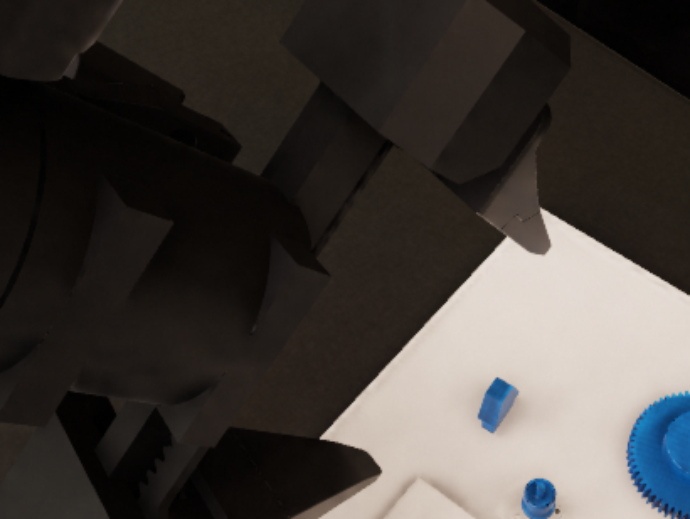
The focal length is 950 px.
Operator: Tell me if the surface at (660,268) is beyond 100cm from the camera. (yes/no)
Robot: No.
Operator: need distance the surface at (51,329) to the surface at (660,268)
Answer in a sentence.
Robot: The estimated distance from the surface at (660,268) to the surface at (51,329) is 37.5cm.
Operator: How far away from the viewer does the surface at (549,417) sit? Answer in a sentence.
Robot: The distance from the camera to the surface at (549,417) comes out to 43.3cm.
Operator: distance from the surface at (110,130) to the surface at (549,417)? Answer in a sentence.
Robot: The Euclidean distance from the surface at (110,130) to the surface at (549,417) measures 30.0cm.
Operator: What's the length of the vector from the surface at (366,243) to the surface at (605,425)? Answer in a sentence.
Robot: Measured point to point, the surface at (366,243) and the surface at (605,425) are 16.1cm apart.
